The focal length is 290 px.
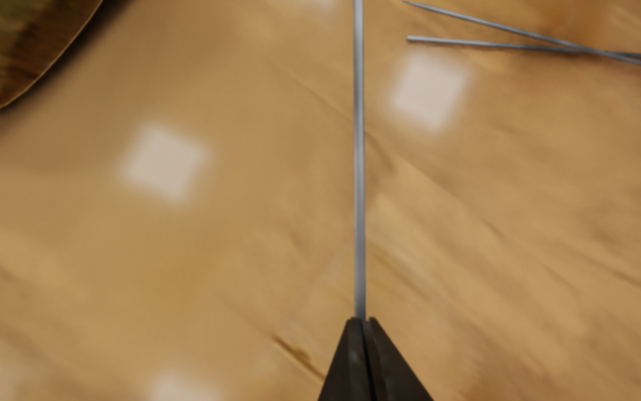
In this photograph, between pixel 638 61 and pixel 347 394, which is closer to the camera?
pixel 347 394

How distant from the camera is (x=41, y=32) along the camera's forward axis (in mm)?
140

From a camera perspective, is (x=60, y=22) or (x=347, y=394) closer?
(x=347, y=394)

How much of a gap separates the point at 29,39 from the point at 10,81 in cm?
2.4

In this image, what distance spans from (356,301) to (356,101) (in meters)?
0.05

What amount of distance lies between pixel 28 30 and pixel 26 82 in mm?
27

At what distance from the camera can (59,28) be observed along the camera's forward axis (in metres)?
0.14

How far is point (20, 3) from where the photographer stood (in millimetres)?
127

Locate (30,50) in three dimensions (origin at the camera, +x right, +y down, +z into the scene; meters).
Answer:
(-0.128, -0.068, 0.142)

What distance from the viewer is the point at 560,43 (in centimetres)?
13.3

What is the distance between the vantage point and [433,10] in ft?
0.46

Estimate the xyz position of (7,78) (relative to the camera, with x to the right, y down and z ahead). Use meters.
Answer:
(-0.141, -0.056, 0.145)

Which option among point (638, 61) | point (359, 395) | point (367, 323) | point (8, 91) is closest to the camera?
point (359, 395)

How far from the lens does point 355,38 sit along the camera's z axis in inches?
2.83

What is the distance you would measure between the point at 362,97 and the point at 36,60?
16.6cm

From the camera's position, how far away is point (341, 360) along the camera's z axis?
4.9 cm

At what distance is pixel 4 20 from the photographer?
5.02 inches
